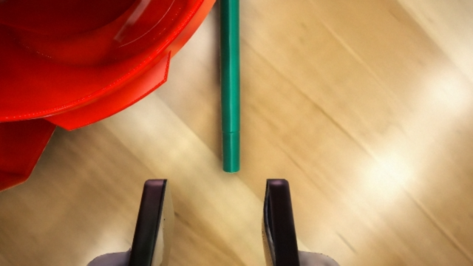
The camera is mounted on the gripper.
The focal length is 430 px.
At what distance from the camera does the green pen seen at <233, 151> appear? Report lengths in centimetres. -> 18.5
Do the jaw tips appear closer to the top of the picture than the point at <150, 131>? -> no
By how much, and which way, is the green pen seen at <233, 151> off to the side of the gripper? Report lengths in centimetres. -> right 0.5
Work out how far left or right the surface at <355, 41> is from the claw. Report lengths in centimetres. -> right 5.9
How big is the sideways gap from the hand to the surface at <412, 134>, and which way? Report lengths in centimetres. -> right 8.6
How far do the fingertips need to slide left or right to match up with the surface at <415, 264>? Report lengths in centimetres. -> right 9.0
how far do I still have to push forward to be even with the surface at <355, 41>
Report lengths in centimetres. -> 7.5
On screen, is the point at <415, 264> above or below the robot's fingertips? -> below
